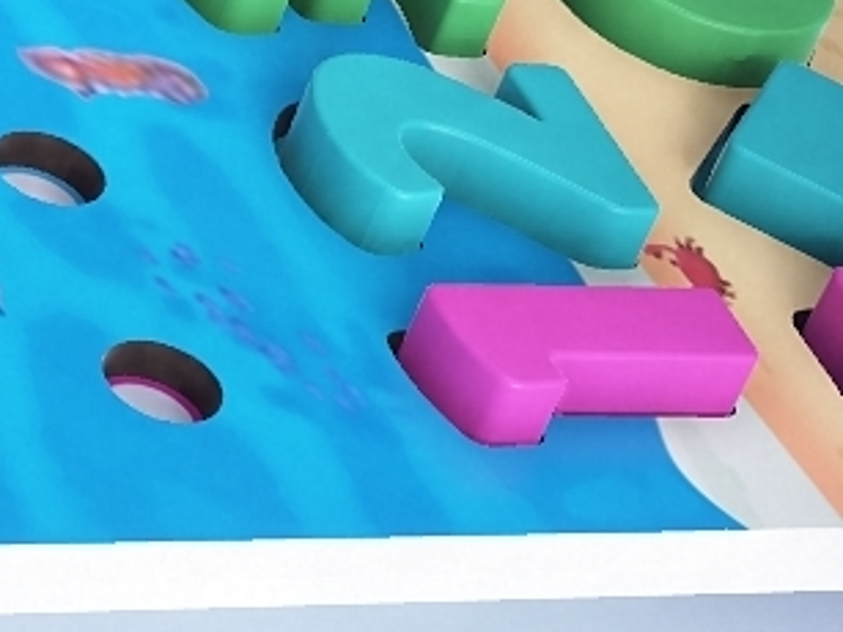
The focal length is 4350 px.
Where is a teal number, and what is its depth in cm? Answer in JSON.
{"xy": [402, 136], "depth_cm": 45.8}
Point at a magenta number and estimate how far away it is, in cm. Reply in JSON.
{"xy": [501, 391], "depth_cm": 42.6}
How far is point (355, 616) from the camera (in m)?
0.47
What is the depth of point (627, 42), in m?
0.50
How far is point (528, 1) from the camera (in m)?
0.50
